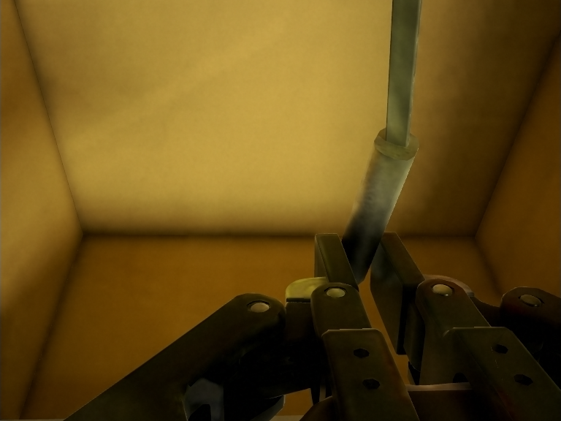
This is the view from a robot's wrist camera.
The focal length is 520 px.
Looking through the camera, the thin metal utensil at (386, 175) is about 13 cm away.
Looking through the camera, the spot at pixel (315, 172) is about 42 cm away.
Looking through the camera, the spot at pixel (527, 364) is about 9 cm away.
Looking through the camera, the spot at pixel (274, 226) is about 46 cm away.
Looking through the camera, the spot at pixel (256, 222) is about 45 cm away.
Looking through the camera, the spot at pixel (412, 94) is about 12 cm away.
